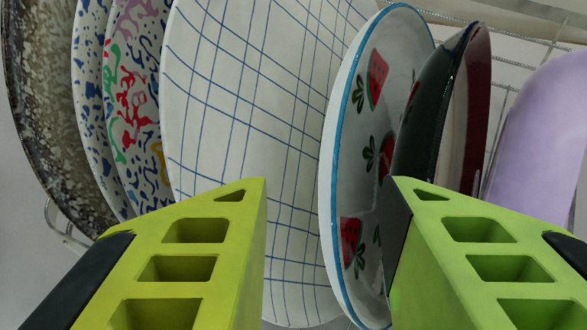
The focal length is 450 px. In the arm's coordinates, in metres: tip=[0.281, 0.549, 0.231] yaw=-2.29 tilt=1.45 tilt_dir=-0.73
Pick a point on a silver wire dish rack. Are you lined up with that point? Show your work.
Silver wire dish rack: pixel (530, 8)
Spot straight below the gripper: below the picture
Error right in the picture ≈ 0.229 m
Error up in the picture ≈ 0.333 m
Picture right, in the arm's axes = (cos(yaw), sin(yaw)) = (cos(-2.29), sin(-2.29)) = (-0.659, -0.752)
Picture up, in the arm's axes = (-sin(yaw), cos(yaw)) = (0.752, -0.659)
Move = error right * picture right + error up * picture up = 0.229 * (-0.659, -0.752) + 0.333 * (0.752, -0.659) = (0.100, -0.392) m
New position = tip + move = (0.281, 0.549) + (0.100, -0.392) = (0.381, 0.157) m
Length of the move = sqrt(0.100^2 + (-0.392)^2) = 0.405 m
Lined up (within 0.02 m)? 0.405 >= 0.02, so no
